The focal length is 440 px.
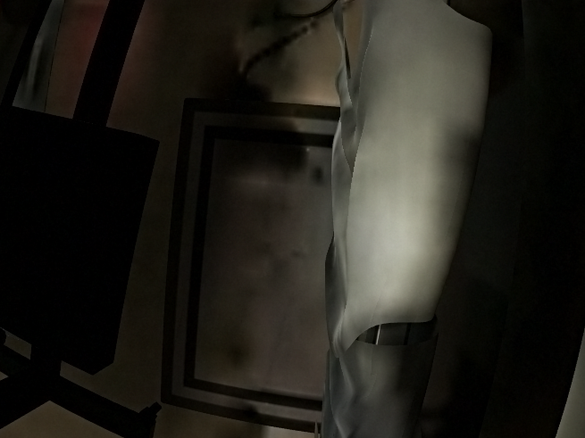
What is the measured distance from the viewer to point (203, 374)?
3.313 feet

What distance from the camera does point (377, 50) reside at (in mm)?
165

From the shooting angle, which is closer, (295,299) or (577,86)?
(577,86)

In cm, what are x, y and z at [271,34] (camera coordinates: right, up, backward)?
(-4.8, 42.9, -95.7)

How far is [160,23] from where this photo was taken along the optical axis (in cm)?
99.3

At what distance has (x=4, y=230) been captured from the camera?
0.820 meters

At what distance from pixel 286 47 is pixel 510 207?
2.836 feet

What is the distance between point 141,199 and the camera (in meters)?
0.844

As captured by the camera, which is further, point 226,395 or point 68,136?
point 226,395

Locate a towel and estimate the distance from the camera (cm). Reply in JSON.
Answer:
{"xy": [382, 210], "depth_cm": 16.5}

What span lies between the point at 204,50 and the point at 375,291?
953mm

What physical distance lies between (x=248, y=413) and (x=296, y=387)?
0.460ft

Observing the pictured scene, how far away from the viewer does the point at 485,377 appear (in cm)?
19.3

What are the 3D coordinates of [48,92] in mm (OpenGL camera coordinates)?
(-672, 343, -1045)

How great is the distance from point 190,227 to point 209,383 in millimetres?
385

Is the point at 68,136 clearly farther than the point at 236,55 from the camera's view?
No

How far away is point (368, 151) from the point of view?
6.78 inches

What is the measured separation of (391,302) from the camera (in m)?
0.158
